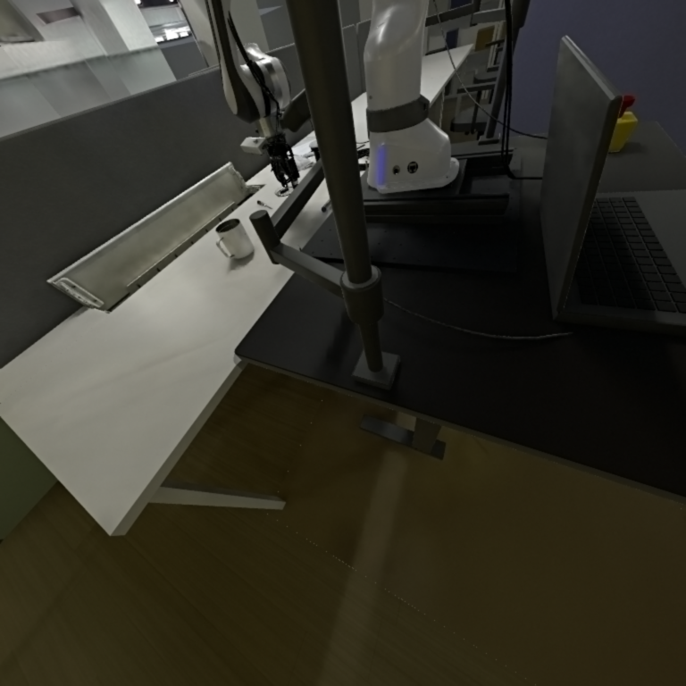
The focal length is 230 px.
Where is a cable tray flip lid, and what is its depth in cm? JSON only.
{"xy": [97, 288], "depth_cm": 82.3}
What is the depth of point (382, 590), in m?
0.768
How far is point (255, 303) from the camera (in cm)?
62.9
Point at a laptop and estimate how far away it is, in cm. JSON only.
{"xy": [617, 242], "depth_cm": 38.0}
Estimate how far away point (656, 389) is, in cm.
26.6
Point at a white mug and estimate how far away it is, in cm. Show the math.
Position in the image: (231, 230)
Edges: (217, 248), (246, 232)
Apparent size = sqrt((246 - 217)**2 + (248 - 232)**2) = 33 px
Physical size ~ 10.4 cm
Depth = focal length * physical size / apparent size = 230 * 10.4 / 33 = 72.5 cm
